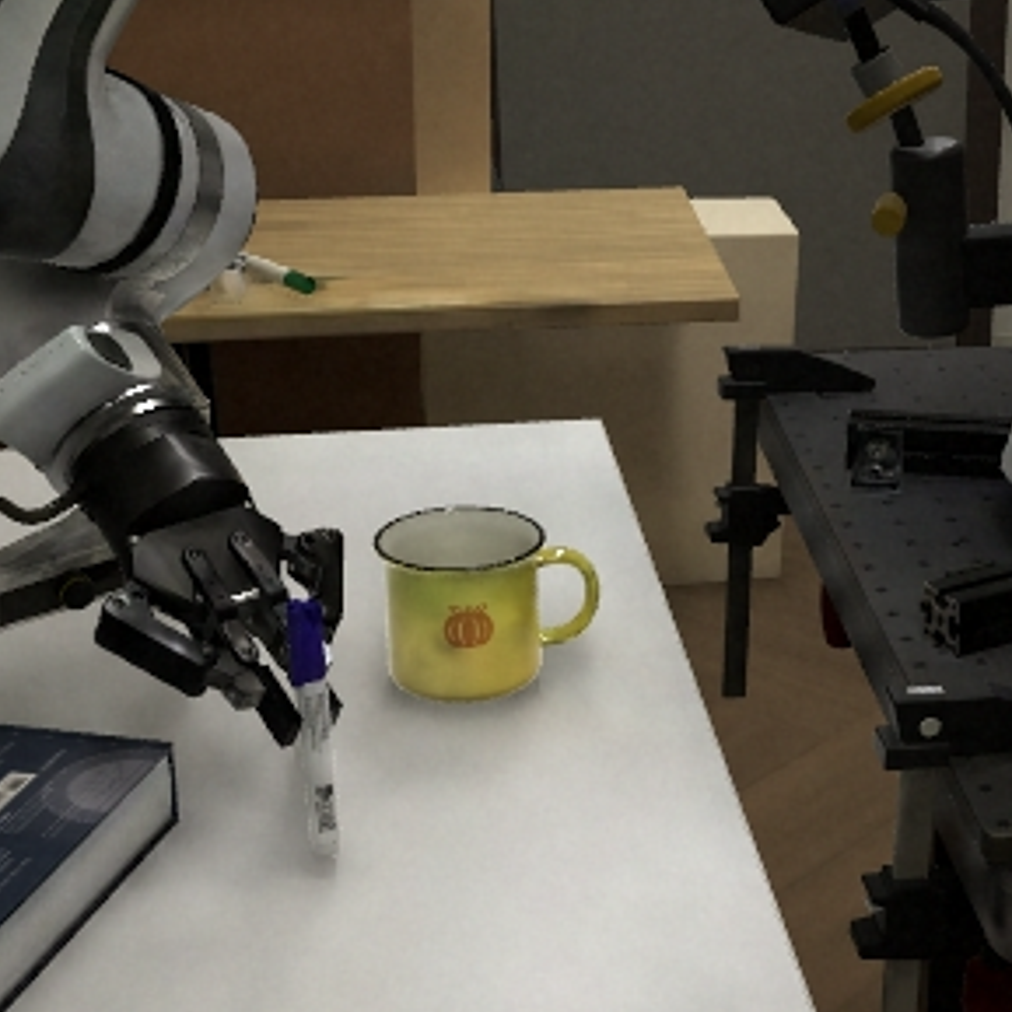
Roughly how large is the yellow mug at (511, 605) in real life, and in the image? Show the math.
True span ≈ 12.3 cm
Endpoints: (385, 605), (598, 605)
Span in the image = 598 - 385 = 213 px
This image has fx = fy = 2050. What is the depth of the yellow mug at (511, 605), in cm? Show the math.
Depth = focal length * true span / span in the image = 2050 * 12.3 / 213 = 118.4 cm
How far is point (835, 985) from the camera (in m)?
2.143
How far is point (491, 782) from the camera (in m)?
1.079
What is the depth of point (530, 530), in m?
1.183
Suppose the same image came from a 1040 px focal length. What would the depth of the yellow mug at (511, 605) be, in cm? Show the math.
Depth = focal length * true span / span in the image = 1040 * 12.3 / 213 = 60.1 cm
